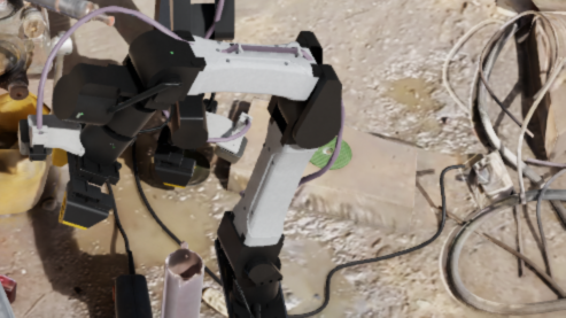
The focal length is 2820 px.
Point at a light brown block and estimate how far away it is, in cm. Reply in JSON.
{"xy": [389, 180], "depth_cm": 445.7}
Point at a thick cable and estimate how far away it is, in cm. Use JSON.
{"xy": [480, 90], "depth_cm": 463.9}
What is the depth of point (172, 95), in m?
3.443
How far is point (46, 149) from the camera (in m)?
3.526
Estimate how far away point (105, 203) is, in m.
3.526
